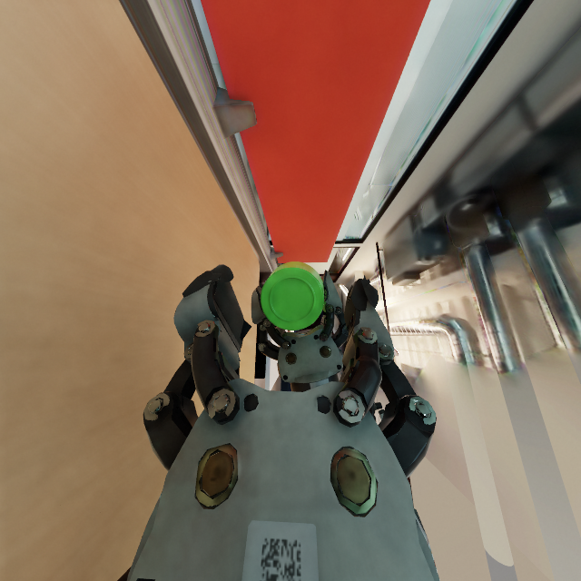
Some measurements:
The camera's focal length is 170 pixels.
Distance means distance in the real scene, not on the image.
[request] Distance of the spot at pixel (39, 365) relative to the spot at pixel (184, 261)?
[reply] 200 mm
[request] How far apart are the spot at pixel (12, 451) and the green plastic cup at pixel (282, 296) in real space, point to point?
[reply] 216 mm
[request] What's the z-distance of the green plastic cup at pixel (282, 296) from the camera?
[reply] 139 mm
